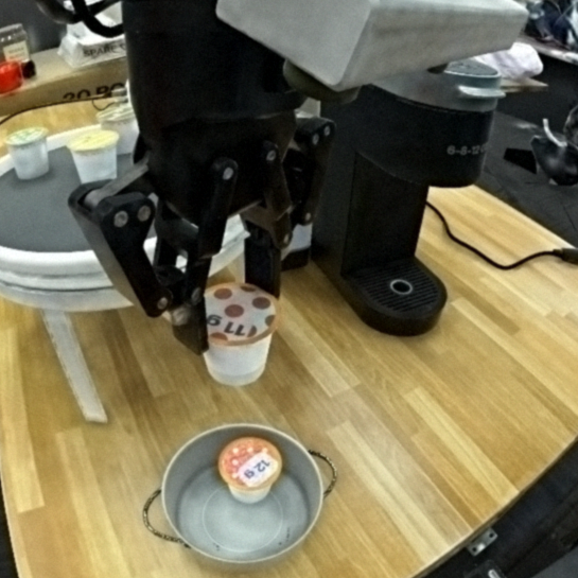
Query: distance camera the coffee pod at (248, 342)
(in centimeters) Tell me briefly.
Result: From the viewpoint of this photo, the coffee pod at (248, 342) is 23.2 centimetres away.
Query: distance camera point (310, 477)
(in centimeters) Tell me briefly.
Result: From the viewpoint of this photo, point (310, 477) is 35.4 centimetres away.
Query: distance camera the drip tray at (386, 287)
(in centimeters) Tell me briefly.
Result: From the viewpoint of this photo, the drip tray at (386, 287) is 56.9 centimetres away.
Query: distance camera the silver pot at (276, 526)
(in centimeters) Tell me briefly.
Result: From the viewpoint of this photo, the silver pot at (276, 526) is 35.3 centimetres away.
